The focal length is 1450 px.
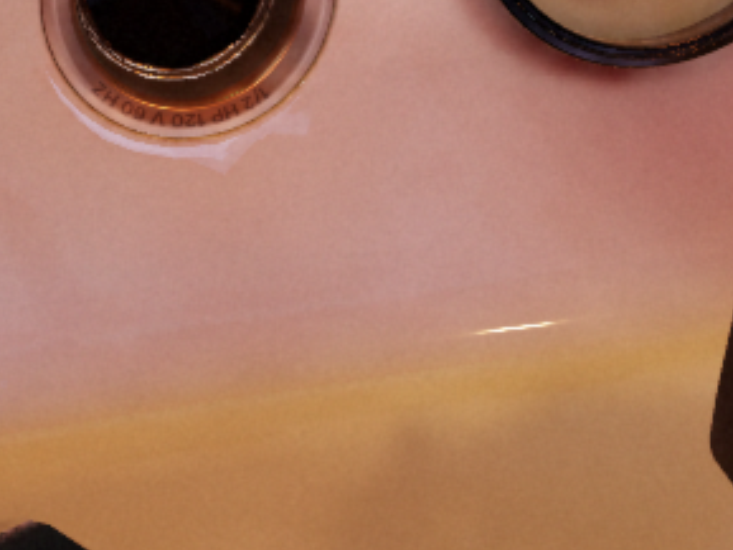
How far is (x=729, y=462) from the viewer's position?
0.563ft

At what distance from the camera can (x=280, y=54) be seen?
22.30 inches

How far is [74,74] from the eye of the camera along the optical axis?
0.541 meters

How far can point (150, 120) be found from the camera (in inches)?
21.98

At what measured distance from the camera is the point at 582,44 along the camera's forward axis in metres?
0.579

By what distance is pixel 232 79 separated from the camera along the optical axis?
577 millimetres
